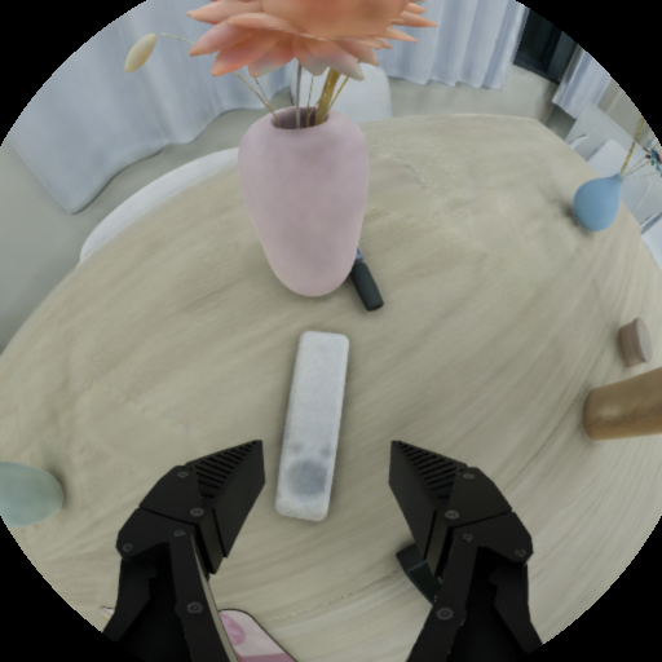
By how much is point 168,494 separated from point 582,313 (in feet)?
1.370

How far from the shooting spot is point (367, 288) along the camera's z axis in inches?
8.21

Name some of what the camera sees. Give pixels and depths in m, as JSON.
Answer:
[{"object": "pink vase", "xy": [300, 199], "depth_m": 0.107}, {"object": "blue vase", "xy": [599, 213], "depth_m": 0.223}, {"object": "light brown cylindrical container", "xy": [612, 406], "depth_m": 0.140}, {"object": "white rectangular bar", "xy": [307, 392], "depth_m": 0.185}]

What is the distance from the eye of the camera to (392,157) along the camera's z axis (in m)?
0.303

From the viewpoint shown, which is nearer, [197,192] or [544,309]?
[544,309]

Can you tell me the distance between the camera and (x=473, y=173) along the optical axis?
0.984ft

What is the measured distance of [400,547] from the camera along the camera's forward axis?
15.4 centimetres

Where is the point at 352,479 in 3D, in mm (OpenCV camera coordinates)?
(16, 112, 176)

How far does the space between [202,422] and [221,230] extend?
19.8cm

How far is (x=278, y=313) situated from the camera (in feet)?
0.727

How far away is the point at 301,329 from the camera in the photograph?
217 millimetres

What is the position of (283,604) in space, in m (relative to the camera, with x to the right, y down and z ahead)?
(-0.040, 0.234, 0.132)

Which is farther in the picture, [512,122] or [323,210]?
[512,122]

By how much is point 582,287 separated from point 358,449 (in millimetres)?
361

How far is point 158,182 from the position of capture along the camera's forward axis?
28.9cm

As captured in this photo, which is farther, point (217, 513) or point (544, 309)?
point (544, 309)

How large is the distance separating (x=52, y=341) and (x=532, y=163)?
87.0 cm

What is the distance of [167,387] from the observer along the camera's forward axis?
19.8 cm
